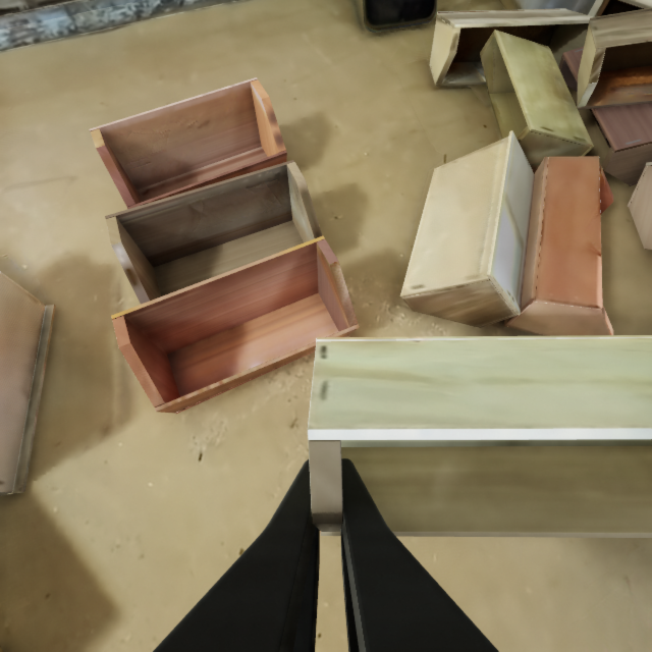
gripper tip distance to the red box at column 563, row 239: 224 millimetres
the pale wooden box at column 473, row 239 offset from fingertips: right 90 millimetres / up 32 millimetres / forward 162 millimetres
